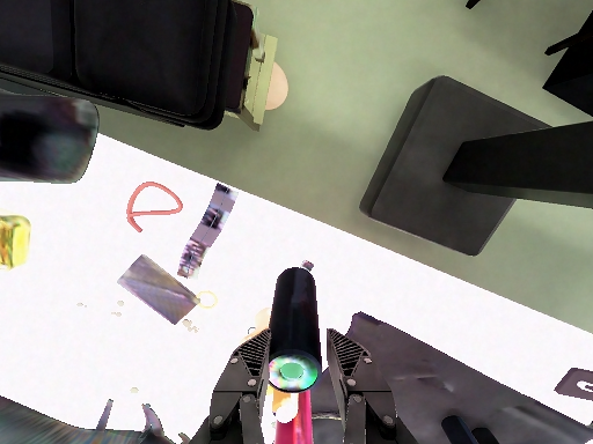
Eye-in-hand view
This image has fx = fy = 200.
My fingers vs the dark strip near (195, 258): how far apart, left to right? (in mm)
The left/right gap between the gripper fingers and the dark strip near (195, 258) measures 189 mm to the left.

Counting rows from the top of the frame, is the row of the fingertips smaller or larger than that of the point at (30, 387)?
The row number is smaller for the fingertips.

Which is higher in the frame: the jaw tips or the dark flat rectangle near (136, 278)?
In the frame, the dark flat rectangle near (136, 278) appears higher than the jaw tips.

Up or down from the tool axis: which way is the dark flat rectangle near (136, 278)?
For pointing at the dark flat rectangle near (136, 278), the required vertical shift in the tool frame is up.

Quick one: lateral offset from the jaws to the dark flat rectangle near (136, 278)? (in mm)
Compared with the fingertips, the dark flat rectangle near (136, 278) sits off to the side by 304 mm to the left.

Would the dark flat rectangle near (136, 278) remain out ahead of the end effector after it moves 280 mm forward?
no

